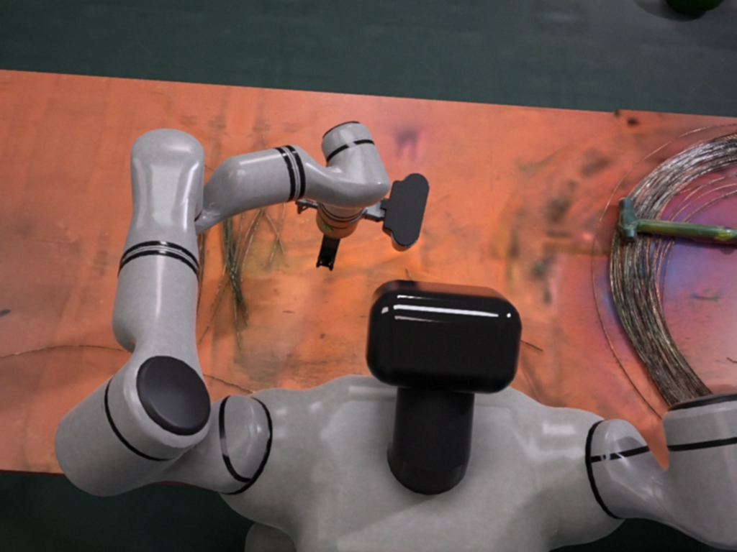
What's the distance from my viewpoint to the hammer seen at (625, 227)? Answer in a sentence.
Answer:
It's 4.3 ft away.
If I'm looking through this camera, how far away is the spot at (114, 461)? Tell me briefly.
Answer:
2.0 ft from the camera.
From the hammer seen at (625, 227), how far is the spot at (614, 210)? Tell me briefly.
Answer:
Around 0.2 ft, point to point.
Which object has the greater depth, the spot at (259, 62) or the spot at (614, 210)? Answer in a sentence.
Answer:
The spot at (259, 62), it's more distant.
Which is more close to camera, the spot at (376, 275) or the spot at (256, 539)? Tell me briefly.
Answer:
Looks like the spot at (376, 275).
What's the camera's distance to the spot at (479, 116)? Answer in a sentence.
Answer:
It's 4.7 ft away.
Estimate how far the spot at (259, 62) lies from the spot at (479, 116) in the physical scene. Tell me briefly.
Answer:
Around 3.8 ft, point to point.
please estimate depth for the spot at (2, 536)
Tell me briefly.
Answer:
Roughly 5.9 ft from the viewpoint.
